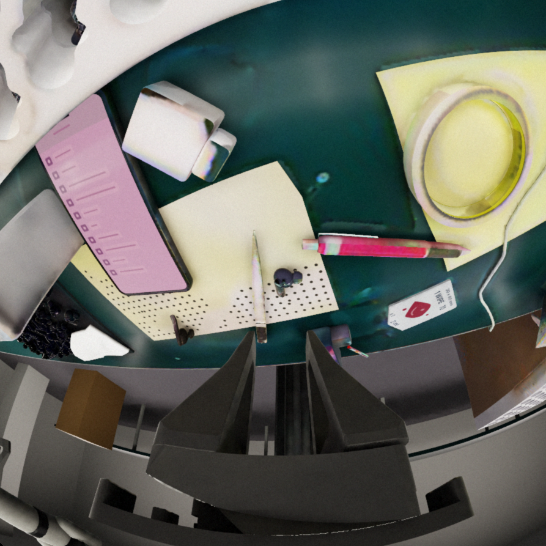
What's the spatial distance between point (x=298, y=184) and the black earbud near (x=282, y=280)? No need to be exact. 3 in.
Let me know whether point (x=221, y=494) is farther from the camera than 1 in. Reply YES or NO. YES.
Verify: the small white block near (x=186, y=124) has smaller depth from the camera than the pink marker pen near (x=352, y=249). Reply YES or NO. YES.
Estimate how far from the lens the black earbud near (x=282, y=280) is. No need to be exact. 8 in.
